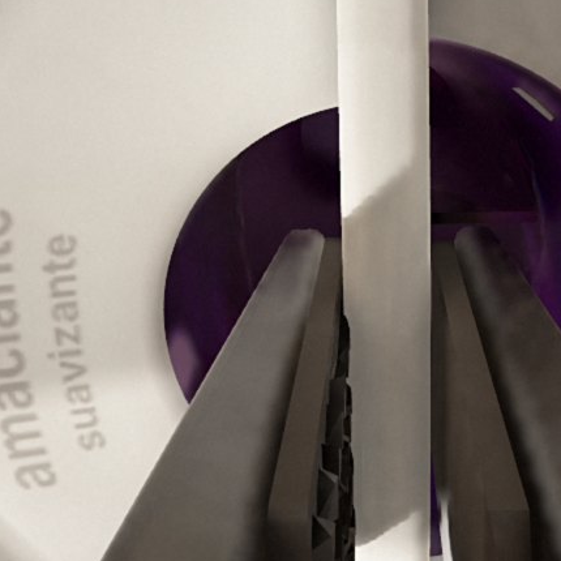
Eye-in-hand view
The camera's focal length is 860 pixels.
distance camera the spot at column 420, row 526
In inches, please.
3.0
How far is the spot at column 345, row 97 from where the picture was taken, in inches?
2.7
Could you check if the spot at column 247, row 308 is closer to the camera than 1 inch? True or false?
false
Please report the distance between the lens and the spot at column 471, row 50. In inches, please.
3.8
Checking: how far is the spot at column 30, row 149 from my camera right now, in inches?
3.6
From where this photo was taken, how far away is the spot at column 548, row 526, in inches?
1.5
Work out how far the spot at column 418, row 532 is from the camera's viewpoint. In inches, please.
3.0
